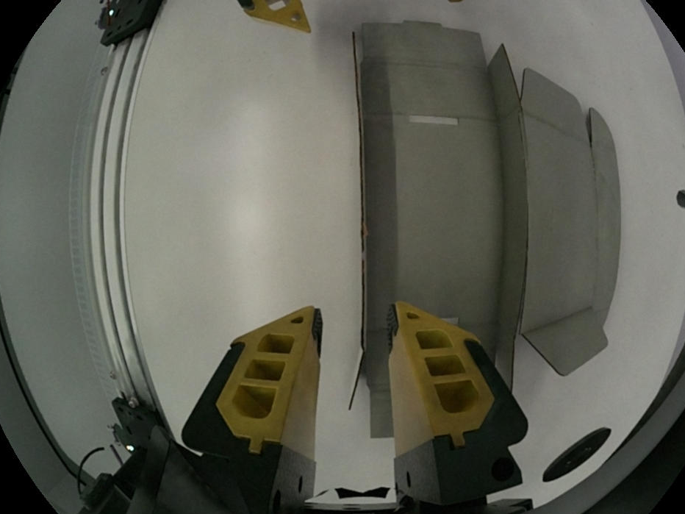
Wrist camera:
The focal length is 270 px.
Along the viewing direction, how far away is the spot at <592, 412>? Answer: 17.9cm.
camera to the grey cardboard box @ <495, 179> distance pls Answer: 15.8cm.
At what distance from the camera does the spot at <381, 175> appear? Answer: 16.5cm.
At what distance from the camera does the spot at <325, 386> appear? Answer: 19.2cm.
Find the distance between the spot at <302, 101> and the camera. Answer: 16.4cm.
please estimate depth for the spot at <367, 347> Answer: 17.8cm.
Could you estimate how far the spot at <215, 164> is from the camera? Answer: 17.5cm.
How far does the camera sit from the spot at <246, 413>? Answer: 6.4cm.
